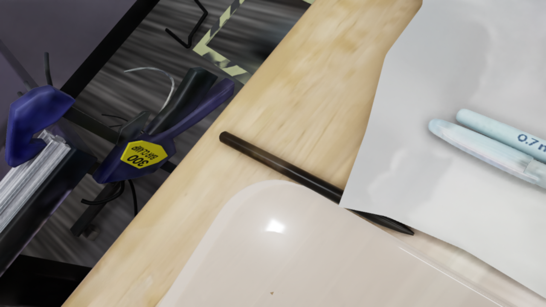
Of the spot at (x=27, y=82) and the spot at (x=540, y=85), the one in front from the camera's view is the spot at (x=540, y=85).
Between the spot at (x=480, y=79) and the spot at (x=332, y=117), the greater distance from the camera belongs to the spot at (x=332, y=117).
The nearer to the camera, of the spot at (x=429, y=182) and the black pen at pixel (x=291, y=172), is the spot at (x=429, y=182).
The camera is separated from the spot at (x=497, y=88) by 23.0 centimetres.
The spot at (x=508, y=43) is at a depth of 23.4 centimetres.
